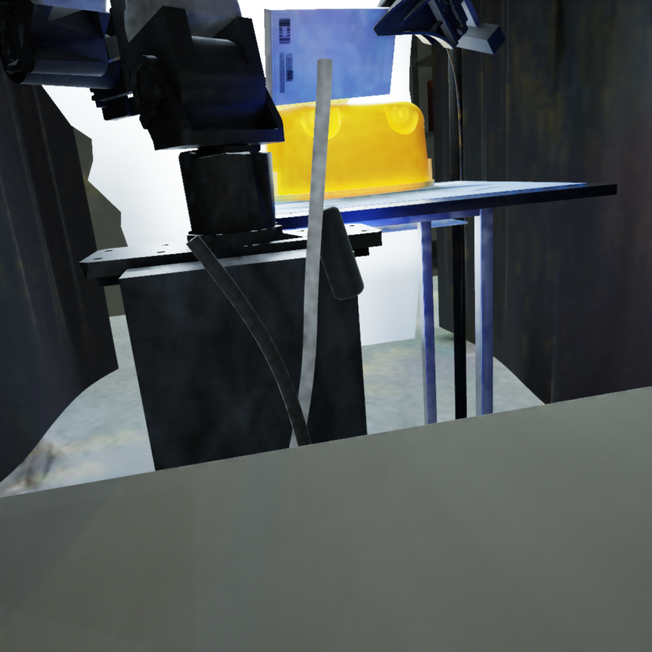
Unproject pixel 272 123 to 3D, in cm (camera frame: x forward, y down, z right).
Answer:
(38.3, -14.1, -3.7)

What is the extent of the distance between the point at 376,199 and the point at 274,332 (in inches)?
17.60

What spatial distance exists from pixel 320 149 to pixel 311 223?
0.115 feet

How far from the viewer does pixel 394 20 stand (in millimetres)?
681

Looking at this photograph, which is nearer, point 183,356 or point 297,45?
point 183,356

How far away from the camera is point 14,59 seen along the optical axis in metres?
0.50

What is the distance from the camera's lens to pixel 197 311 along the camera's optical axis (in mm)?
329

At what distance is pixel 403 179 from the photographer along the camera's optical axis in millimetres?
871

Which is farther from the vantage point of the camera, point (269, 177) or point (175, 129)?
point (269, 177)

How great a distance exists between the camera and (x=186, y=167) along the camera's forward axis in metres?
0.36

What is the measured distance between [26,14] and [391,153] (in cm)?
52.5

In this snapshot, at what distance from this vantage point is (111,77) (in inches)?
24.13

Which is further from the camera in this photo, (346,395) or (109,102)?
(109,102)

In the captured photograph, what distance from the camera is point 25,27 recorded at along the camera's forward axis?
48.3 cm

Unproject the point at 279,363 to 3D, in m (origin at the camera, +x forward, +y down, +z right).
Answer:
(0.222, 0.015, -0.019)

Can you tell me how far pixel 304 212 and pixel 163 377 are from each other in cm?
36.5

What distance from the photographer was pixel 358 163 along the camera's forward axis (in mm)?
842
